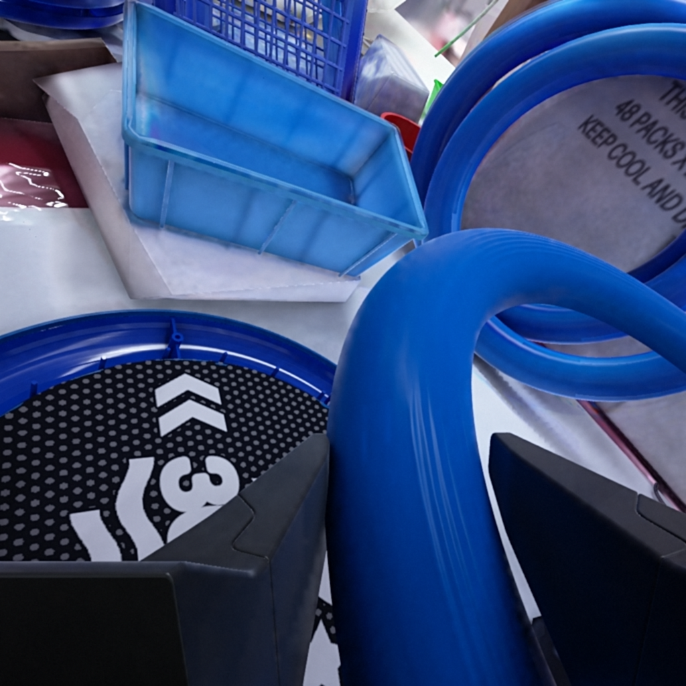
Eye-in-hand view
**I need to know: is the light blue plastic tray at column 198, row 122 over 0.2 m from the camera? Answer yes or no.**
Yes.

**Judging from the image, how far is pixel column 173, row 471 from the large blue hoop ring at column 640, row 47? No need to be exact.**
About 0.45 m.

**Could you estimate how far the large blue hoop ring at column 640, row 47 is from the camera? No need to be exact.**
About 0.37 m.

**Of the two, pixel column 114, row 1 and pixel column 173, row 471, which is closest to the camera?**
Pixel column 173, row 471.

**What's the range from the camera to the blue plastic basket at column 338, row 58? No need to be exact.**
About 0.39 m.

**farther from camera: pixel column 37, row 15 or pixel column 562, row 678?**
Pixel column 37, row 15.

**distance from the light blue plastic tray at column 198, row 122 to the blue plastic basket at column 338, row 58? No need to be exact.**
About 0.13 m.

